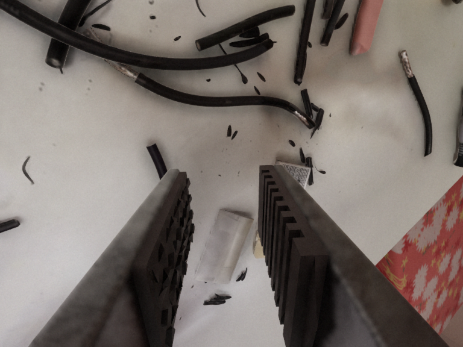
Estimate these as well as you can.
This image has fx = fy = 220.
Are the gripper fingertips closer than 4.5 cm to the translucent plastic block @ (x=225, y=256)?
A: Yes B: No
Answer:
B
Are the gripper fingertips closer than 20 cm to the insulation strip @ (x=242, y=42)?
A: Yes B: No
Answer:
A
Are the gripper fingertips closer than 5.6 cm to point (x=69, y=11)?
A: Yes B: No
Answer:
B
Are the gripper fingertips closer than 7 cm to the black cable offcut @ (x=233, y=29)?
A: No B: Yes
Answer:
A
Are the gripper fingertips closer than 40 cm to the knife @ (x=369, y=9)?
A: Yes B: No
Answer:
A
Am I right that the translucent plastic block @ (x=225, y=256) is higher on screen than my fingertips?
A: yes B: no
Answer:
B
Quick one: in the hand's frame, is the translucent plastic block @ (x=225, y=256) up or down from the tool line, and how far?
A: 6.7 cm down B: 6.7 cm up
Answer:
A
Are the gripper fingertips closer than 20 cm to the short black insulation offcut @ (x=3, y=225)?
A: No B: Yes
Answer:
B
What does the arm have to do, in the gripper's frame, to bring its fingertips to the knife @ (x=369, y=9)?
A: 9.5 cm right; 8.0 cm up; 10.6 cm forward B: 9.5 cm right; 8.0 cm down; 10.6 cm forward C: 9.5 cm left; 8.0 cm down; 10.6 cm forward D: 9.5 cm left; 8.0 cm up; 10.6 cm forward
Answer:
A
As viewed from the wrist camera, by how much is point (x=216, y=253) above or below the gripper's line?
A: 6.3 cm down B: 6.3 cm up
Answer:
A
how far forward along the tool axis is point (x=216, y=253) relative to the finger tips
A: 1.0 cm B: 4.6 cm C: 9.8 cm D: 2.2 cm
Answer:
B
